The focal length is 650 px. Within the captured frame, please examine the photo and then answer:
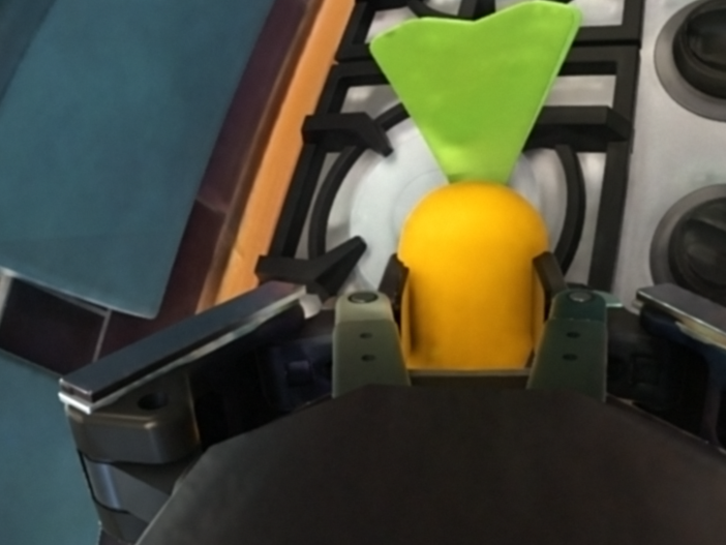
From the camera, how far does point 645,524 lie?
37 mm

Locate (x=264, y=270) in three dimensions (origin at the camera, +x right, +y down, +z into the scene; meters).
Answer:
(-0.038, -0.001, 0.248)

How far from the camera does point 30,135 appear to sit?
0.604 ft

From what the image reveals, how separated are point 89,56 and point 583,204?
175 mm

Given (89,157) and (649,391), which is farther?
(89,157)

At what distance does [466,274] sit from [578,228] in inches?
2.48

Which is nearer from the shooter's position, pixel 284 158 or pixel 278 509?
pixel 278 509

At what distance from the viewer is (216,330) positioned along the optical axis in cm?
12.2

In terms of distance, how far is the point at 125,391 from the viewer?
104 millimetres

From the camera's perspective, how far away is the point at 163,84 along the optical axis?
23.3cm

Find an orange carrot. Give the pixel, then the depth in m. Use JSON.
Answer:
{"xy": [484, 296], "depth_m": 0.165}

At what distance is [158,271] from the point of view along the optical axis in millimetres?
245

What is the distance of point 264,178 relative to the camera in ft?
1.03

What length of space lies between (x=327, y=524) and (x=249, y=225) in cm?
27.7

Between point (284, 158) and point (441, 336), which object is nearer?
point (441, 336)

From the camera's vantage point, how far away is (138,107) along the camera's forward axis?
223 mm

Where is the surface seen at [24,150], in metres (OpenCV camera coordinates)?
(-0.107, -0.036, 0.183)

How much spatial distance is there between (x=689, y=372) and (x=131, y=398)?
0.11 m
